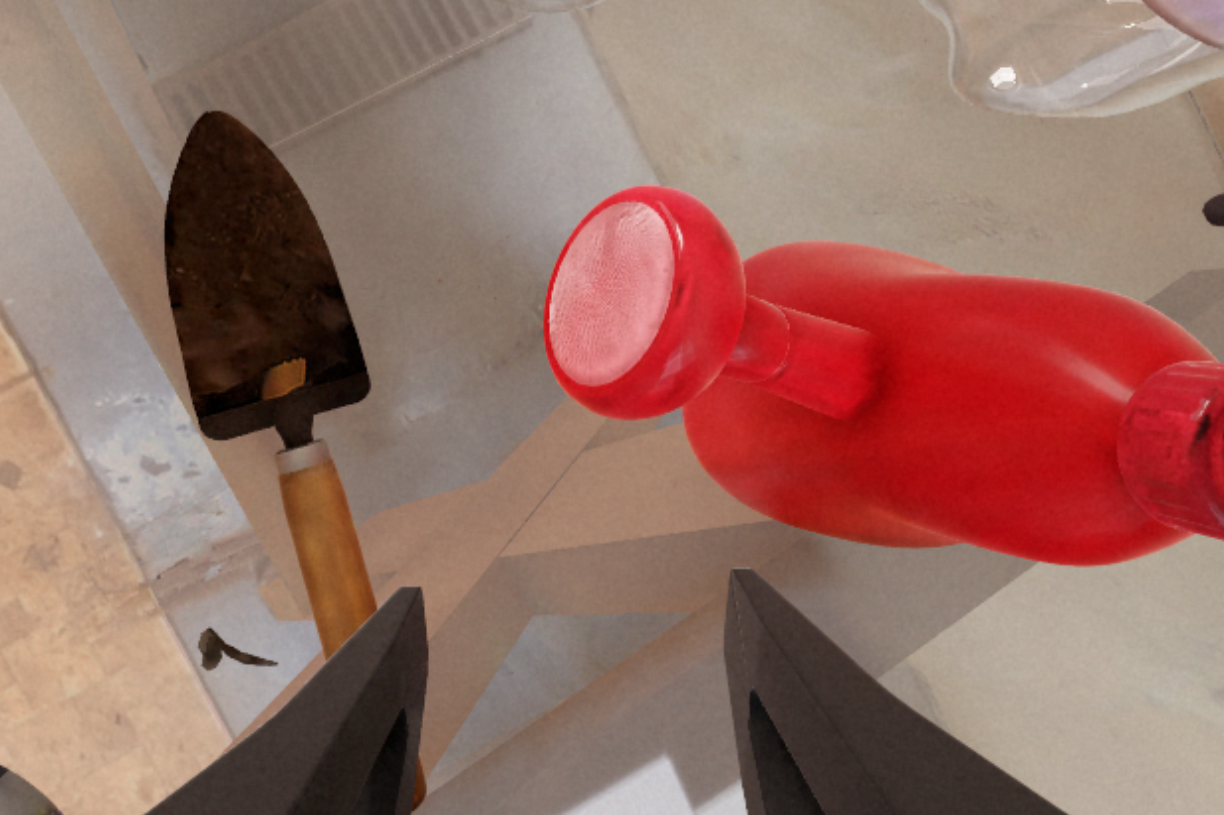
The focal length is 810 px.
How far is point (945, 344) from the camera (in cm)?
18.4
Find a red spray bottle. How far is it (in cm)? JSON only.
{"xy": [996, 435], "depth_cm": 17.0}
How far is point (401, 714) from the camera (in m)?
0.097
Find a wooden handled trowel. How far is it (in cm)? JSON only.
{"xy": [252, 320], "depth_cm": 28.5}
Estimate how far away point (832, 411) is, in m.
0.196
